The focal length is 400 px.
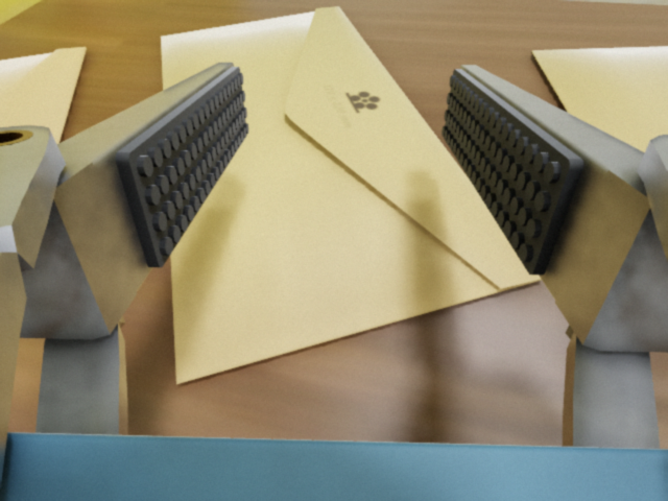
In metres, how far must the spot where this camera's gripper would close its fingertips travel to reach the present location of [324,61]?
0.091

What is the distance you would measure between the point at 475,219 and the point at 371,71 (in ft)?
0.338

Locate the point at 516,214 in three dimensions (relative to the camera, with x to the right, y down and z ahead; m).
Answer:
(0.032, -0.006, 0.072)

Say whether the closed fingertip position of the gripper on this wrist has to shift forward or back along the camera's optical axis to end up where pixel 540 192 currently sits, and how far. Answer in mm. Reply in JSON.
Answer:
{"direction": "back", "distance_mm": 63}

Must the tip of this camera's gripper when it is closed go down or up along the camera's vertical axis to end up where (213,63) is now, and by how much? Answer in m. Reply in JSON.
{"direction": "up", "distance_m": 0.050}

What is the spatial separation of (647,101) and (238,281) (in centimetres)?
18.4

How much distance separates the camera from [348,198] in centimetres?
14.3

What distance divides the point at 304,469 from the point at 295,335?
9.3 cm

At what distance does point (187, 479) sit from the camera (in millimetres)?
19

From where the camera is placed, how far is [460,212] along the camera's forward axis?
13.6 centimetres

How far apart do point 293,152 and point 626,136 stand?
0.131 metres

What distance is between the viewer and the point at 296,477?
19 millimetres

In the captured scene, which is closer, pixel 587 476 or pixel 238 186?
pixel 587 476

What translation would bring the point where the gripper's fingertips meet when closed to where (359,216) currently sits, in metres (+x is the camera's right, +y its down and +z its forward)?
(0.005, 0.035, 0.012)

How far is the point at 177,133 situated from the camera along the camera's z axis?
0.073m

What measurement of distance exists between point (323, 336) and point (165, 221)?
0.057 meters

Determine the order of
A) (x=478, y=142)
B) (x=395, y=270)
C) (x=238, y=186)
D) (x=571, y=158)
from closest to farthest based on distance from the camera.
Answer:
1. (x=571, y=158)
2. (x=478, y=142)
3. (x=395, y=270)
4. (x=238, y=186)

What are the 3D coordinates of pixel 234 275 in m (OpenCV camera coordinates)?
(-0.031, 0.008, 0.125)

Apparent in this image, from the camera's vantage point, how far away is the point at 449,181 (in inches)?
5.74

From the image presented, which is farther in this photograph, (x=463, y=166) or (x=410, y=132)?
(x=410, y=132)

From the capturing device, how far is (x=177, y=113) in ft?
0.246

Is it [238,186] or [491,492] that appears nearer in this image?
[491,492]

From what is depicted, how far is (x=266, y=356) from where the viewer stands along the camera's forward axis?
0.353 ft

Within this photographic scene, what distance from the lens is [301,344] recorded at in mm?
109

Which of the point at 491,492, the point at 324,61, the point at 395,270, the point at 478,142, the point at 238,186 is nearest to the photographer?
the point at 491,492

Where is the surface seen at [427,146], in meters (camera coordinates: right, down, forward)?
(0.037, -0.041, 0.159)
